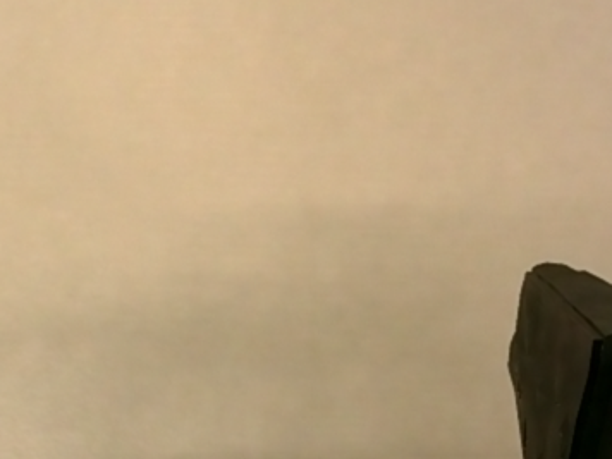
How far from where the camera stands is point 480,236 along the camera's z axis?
0.401 metres

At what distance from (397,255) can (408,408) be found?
0.043 meters

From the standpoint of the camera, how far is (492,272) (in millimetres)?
400

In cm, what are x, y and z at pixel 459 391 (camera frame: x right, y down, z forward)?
(4.2, 4.5, 39.3)

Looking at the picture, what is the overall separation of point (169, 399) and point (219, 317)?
0.027 m

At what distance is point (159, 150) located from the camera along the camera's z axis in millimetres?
391

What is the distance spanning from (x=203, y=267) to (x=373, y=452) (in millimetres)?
69

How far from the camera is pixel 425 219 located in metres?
0.400

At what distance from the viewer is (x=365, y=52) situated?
15.93 inches

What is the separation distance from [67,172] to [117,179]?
0.046 feet

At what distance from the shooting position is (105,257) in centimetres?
38.3

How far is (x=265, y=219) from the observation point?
392 mm

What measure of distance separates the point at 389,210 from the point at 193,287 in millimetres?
60

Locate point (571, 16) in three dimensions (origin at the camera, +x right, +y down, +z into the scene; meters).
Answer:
(0.076, -0.061, 0.416)

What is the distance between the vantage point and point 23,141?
38.5 cm

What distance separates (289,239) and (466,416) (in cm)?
6.9

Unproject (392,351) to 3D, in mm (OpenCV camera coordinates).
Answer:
(24, 34, 392)

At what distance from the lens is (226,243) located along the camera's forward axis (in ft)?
1.278
